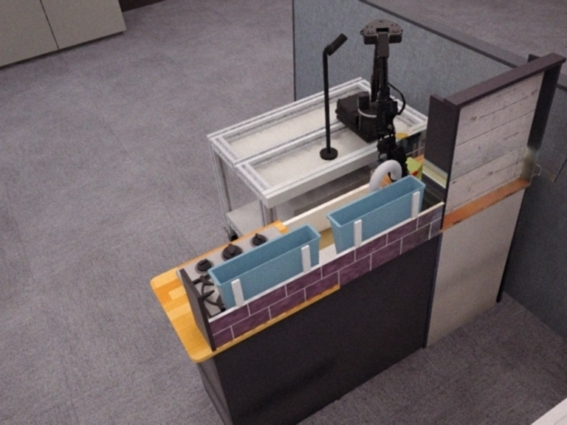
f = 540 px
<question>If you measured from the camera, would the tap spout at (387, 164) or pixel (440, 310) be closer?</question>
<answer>The tap spout at (387, 164)</answer>
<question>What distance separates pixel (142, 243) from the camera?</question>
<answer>2.27 m</answer>
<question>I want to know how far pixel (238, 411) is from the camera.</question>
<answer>1.40 m</answer>
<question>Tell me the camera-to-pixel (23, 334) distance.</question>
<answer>1.96 m</answer>
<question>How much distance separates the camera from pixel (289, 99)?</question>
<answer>3.08 m</answer>
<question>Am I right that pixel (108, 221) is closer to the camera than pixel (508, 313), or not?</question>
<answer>Nope</answer>
